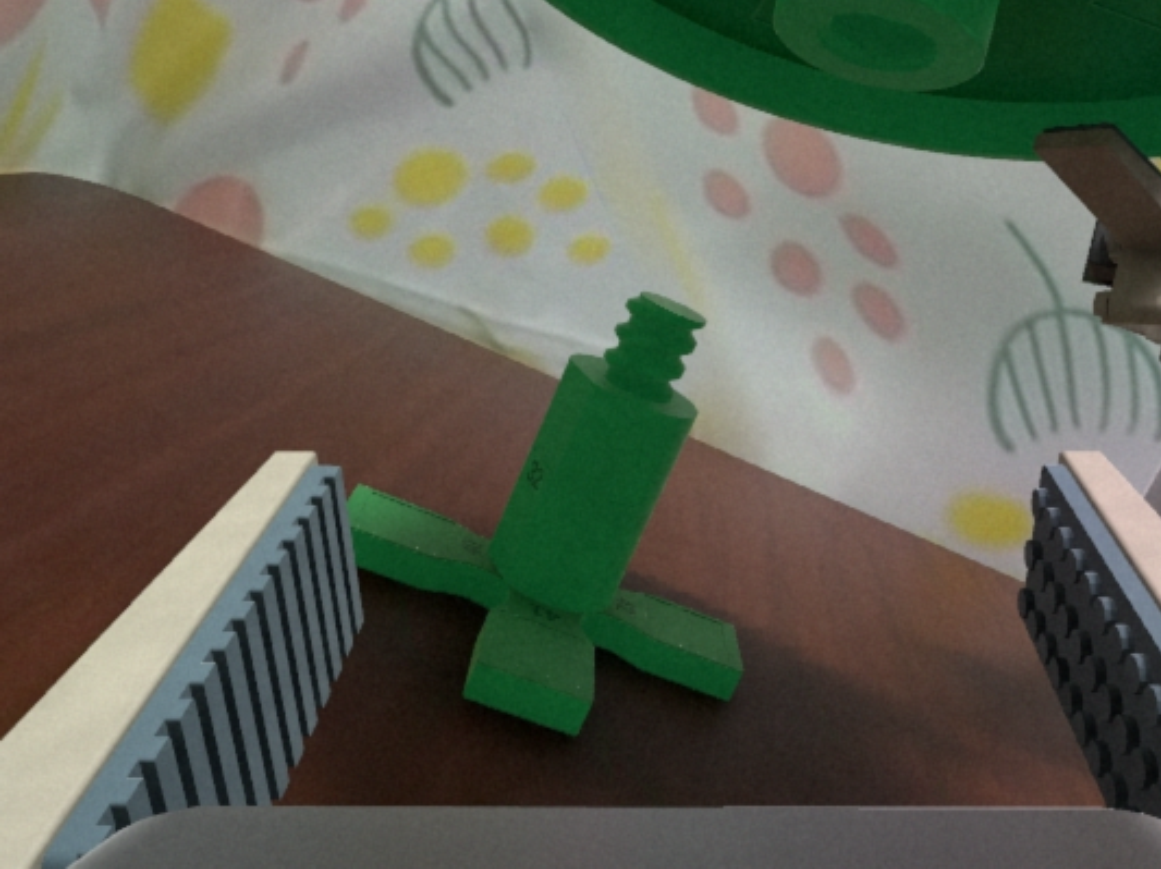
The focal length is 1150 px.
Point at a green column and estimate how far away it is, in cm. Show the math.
Pixel: (597, 427)
Edge pixels: (540, 602), (670, 300)
Apparent size = √((670 - 540)² + (602 - 300)²) = 329 px
Physical size ≈ 9.7 cm
Depth = focal length × physical size / apparent size = 1150 × 9.7 / 329 = 33.9 cm
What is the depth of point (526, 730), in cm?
29.7
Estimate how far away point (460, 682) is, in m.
0.304
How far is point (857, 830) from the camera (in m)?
0.022
